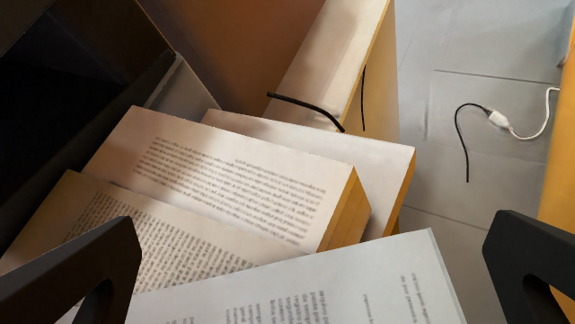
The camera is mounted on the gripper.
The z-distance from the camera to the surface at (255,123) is 0.366 m.
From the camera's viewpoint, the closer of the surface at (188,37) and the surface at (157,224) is the surface at (157,224).
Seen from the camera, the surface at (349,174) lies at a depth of 0.214 m.
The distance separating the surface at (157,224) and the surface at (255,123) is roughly 0.167 m.
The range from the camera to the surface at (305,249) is 0.199 m.
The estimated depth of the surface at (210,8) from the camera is 0.470 m.
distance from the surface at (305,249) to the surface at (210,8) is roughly 0.396 m
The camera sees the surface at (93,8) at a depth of 0.280 m.
